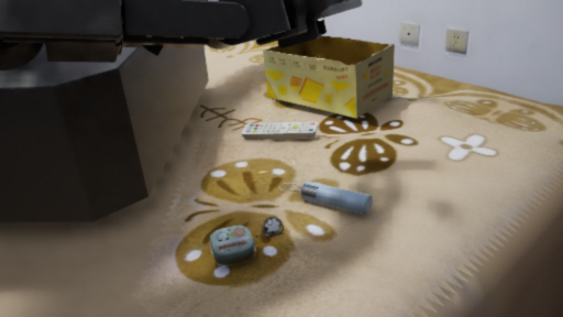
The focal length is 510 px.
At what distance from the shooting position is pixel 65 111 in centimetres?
65.6

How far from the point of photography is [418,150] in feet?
2.966

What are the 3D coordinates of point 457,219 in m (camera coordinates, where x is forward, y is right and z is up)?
(0.725, 0.250, -0.087)

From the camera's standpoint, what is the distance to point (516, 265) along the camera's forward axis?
0.705 meters

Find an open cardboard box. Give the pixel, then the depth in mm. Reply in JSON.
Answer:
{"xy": [323, 64], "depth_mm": 1021}

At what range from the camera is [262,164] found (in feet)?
3.058

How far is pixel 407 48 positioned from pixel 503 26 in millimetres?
417

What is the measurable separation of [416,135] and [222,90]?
1.644ft

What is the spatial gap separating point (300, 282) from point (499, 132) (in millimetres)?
531

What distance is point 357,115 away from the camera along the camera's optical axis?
1027 mm

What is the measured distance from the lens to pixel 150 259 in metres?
0.715

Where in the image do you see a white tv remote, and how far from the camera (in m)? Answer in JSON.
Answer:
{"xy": [300, 131], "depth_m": 0.974}

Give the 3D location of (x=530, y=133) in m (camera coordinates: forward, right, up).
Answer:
(0.945, 0.461, 0.046)

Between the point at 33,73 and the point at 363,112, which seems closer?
the point at 33,73

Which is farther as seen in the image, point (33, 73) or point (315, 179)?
point (315, 179)

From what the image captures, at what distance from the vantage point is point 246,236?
69.9 centimetres

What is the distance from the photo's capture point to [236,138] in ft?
3.335

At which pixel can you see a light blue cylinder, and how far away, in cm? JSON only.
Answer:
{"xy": [360, 199], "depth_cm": 75.9}

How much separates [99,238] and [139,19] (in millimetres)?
355
